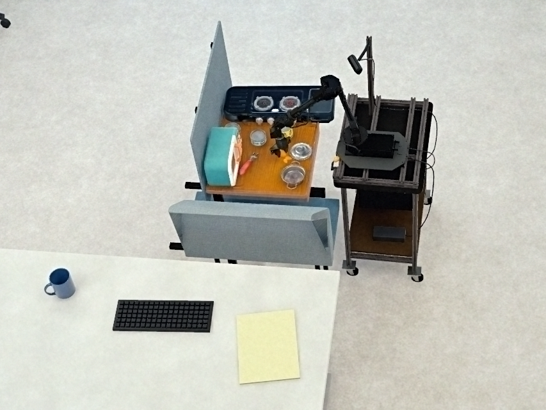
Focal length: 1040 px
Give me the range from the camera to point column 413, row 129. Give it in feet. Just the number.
14.2
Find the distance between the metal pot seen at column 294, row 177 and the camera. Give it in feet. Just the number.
13.8
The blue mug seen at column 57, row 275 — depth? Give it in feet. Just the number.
12.8
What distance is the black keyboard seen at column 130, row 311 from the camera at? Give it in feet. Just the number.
12.5
